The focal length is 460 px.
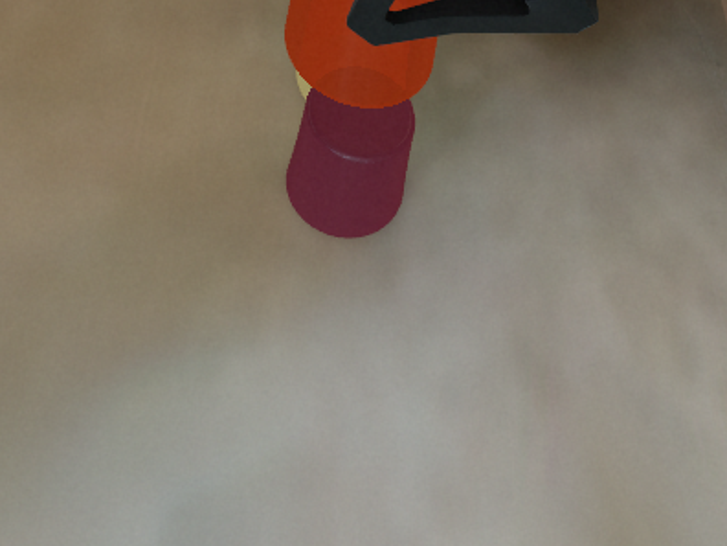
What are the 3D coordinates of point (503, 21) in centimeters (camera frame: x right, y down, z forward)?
(4.6, -7.9, 14.0)

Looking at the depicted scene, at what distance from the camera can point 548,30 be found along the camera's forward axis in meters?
0.137

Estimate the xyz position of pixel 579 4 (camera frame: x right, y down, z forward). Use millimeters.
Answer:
(63, -75, 123)

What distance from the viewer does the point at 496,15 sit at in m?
0.139

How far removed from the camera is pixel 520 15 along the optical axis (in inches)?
5.33

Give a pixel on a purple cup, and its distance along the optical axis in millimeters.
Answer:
[353,159], 226 millimeters

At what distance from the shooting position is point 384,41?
0.167 meters

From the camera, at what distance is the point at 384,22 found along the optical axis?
158 millimetres

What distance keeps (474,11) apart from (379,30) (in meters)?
0.035

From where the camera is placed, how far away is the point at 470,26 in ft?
0.488

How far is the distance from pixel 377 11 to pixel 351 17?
0.011m

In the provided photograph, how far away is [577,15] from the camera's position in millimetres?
127

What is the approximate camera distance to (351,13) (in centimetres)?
15.8
